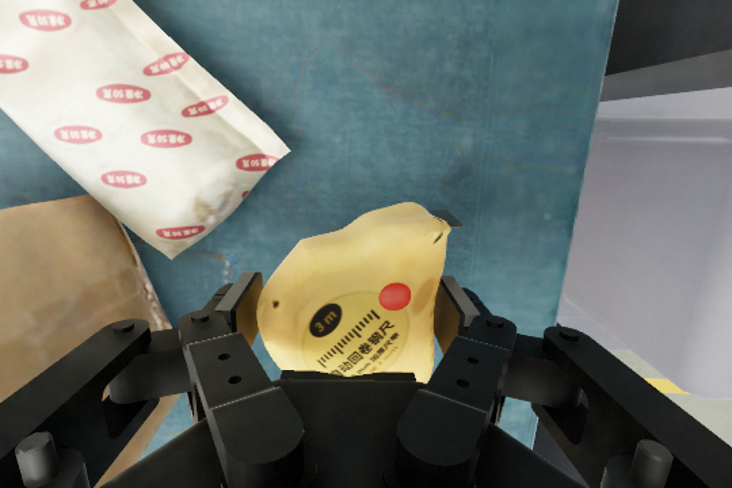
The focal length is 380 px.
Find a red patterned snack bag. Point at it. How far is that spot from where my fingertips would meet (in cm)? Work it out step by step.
Where the fingertips would meet: pixel (347, 295), depth: about 15.4 cm
Red patterned snack bag: pixel (190, 140), depth: about 18.8 cm
Ahead = object depth - fingertip depth = 18.8 - 15.4 = 3.4 cm
Right of the fingertips: about -7.9 cm
Down from the fingertips: about -7.3 cm
Straight-line distance = sqrt(ahead^2 + right^2 + down^2) = sqrt(3.4^2 + (-7.9)^2 + (-7.3)^2) = 11.3 cm
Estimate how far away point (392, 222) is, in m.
0.127
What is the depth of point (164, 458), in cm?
6.3
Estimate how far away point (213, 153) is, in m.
0.191
